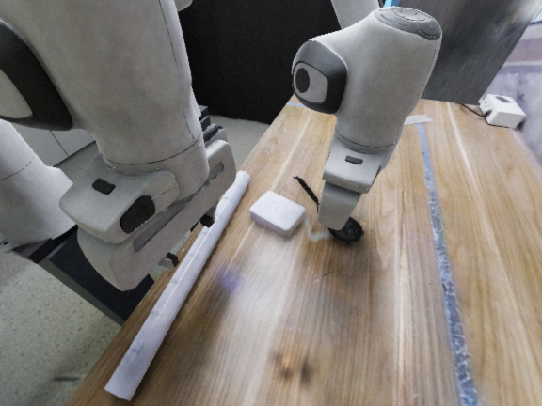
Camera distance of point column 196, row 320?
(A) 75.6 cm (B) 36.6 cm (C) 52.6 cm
B
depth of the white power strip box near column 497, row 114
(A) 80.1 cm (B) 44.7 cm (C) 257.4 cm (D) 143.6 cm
A
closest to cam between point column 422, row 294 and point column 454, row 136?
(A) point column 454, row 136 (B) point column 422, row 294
B
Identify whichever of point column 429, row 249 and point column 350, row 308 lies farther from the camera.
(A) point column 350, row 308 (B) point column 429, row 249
B
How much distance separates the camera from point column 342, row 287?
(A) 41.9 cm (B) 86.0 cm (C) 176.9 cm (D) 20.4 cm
A
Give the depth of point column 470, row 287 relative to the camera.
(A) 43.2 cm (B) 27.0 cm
A
